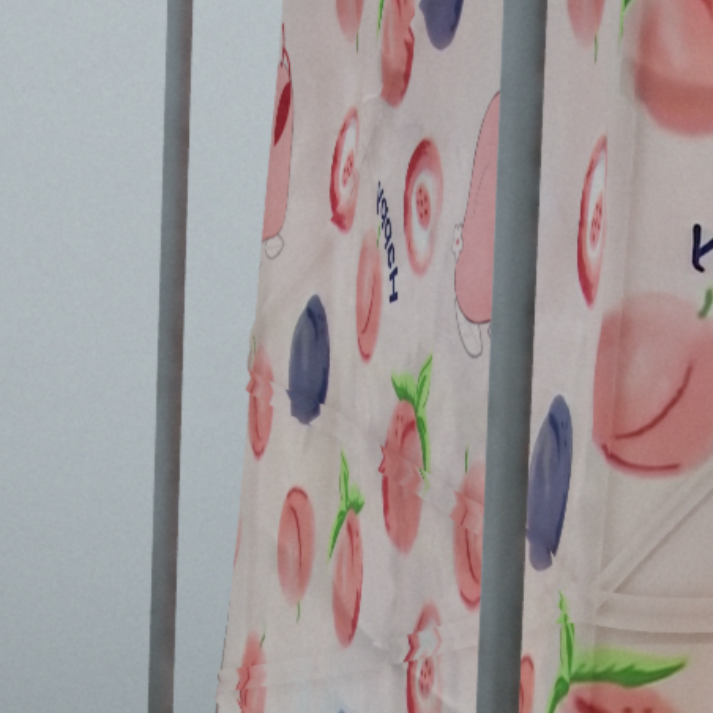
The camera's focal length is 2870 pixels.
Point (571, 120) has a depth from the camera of 1.82 meters.
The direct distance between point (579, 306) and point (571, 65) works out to 0.16 meters.
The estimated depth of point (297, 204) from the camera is 2.45 meters.
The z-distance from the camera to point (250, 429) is 2.56 meters.
